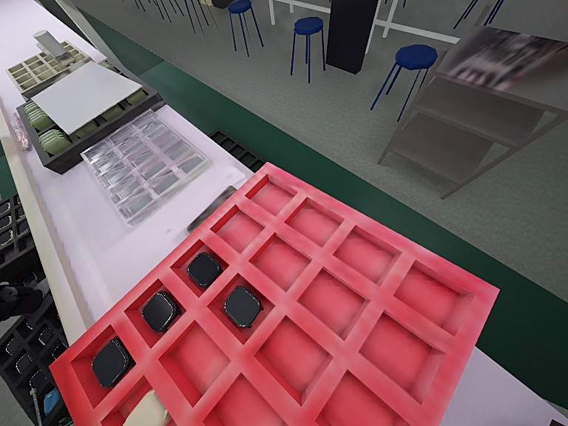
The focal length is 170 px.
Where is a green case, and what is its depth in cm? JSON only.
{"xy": [40, 126], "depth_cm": 48.9}
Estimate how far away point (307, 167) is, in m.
0.687
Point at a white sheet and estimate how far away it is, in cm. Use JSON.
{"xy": [86, 85], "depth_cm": 52.3}
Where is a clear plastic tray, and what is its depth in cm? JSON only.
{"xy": [162, 163], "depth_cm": 43.7}
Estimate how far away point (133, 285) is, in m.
0.323
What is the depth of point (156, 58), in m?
1.188
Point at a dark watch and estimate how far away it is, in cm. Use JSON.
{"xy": [162, 319], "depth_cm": 22.5}
